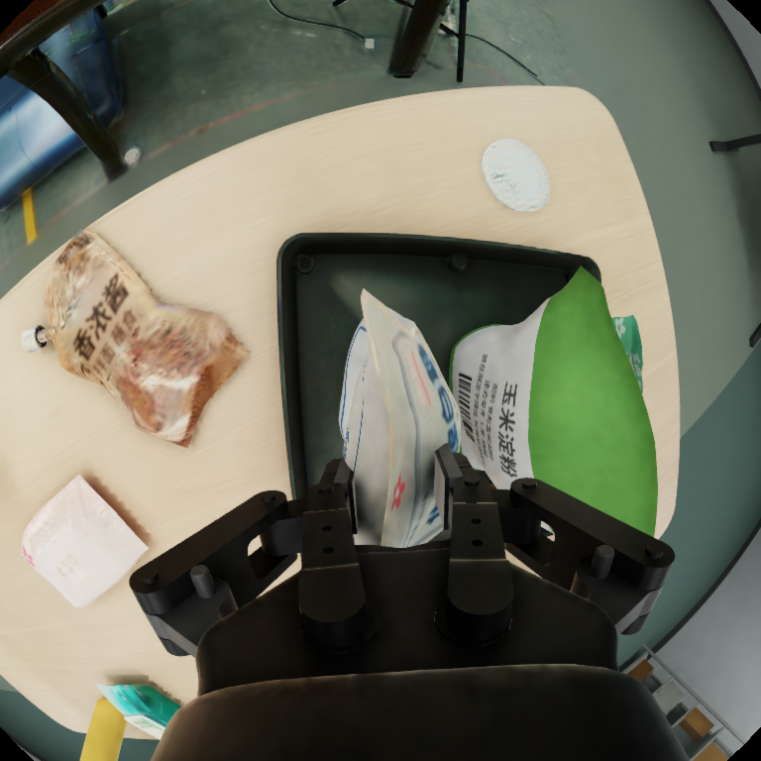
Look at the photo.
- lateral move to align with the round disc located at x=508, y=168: right 4 inches
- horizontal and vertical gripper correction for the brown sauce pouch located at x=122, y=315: left 8 inches; up 3 inches
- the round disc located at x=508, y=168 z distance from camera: 11 inches
